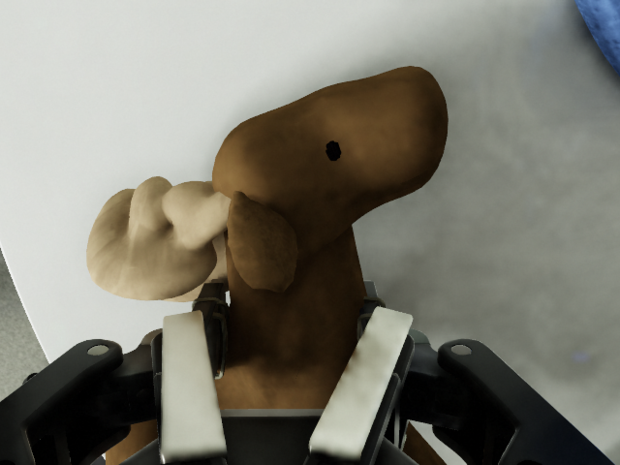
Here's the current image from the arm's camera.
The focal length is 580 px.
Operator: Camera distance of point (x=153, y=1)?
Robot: 19.9 centimeters
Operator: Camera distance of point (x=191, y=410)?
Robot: 12.0 centimeters
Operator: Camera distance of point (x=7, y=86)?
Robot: 20.9 centimeters
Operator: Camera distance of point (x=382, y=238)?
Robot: 23.0 centimeters
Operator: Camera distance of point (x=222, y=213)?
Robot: 16.2 centimeters
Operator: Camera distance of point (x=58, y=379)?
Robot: 14.2 centimeters
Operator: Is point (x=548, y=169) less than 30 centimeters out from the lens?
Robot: yes
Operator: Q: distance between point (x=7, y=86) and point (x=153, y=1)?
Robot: 6.1 centimeters
